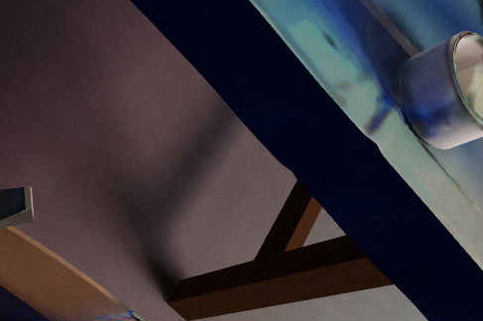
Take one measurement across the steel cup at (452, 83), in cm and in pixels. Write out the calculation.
True size ≈ 4.9 cm
Edge pixels: (433, 46), (479, 137)
Size in the image = √((479 − 433)² + (137 − 46)²) = 102 px
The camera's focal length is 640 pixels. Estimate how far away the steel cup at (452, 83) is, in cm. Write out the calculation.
Distance from the camera = focal length × true size ÷ size in the image = 640 × 4.9 ÷ 102 = 30.7 cm
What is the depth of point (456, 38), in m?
0.299
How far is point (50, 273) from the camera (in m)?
0.694
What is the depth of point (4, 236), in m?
0.661
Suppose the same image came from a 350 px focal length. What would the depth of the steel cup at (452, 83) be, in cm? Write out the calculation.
Distance from the camera = focal length × true size ÷ size in the image = 350 × 4.9 ÷ 102 = 16.8 cm
